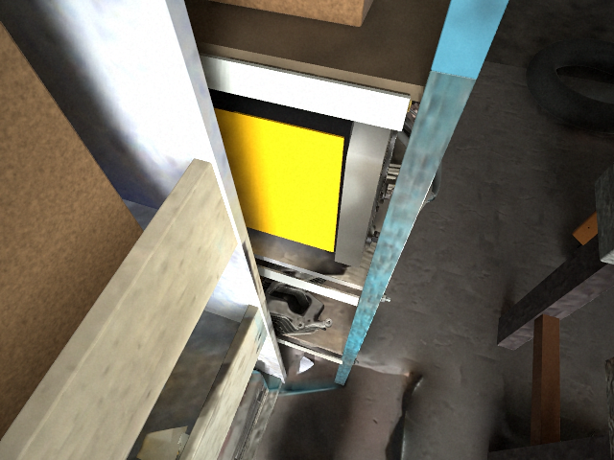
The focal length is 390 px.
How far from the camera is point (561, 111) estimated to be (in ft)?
4.847

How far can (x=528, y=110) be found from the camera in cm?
157.0

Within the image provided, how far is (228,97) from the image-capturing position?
36.5 centimetres

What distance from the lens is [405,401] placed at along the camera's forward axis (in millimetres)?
982

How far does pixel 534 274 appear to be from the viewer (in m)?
1.170

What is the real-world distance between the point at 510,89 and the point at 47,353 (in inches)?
73.30

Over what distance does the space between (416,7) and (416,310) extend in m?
0.939

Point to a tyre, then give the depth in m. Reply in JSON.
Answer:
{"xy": [546, 85], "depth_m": 1.507}

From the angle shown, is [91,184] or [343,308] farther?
[343,308]

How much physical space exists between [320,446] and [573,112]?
1464 mm

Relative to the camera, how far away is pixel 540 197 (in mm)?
1328

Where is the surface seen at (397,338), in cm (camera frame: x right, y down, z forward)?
(25.1, 30.2, 106.9)

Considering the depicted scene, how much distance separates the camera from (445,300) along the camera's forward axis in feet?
3.703

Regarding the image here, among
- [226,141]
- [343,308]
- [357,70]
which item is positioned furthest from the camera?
[343,308]

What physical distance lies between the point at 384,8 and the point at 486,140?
4.437 feet

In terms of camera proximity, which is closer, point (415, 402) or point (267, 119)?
point (267, 119)

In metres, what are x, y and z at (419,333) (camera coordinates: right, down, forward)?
(0.315, 0.288, 1.077)

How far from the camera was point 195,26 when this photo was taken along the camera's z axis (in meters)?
0.287
